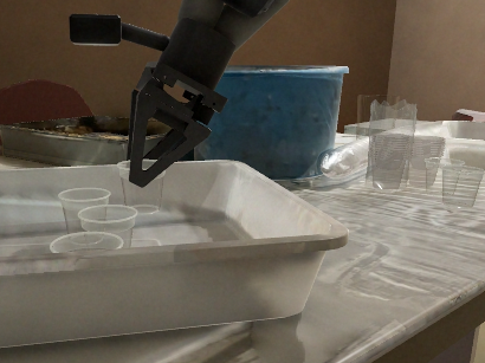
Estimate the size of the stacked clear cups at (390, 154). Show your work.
True size ≈ 12.2 cm
Edge pixels: (388, 192), (394, 104)
Apparent size = √((394 − 388)² + (192 − 104)²) = 88 px
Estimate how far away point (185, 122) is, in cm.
40.7
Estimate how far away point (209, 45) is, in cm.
40.8
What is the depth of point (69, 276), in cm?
26.5
